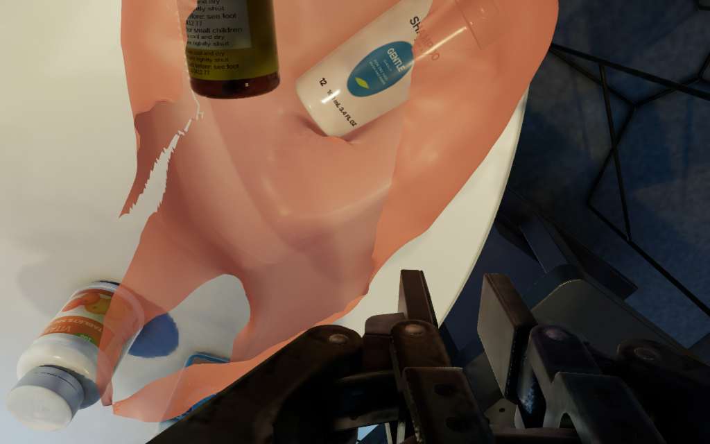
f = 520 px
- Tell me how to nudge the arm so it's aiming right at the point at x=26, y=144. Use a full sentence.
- Depth aside, aligning with the point at x=26, y=144 needs a move of 247 mm to the left and 23 mm up.
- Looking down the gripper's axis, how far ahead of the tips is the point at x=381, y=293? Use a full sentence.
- Projected onto the approach axis, the distance from the fingertips to the point at x=381, y=293 comes to 197 mm.
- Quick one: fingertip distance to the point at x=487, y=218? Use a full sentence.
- From the fingertips, the distance to the point at x=487, y=218 comes to 196 mm.
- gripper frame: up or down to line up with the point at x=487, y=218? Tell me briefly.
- It's down in the gripper's frame.
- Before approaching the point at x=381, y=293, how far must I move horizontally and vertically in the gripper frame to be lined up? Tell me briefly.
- Go 15 mm to the left and 90 mm down.
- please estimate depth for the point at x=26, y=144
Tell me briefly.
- The point at x=26, y=144 sits 335 mm from the camera.
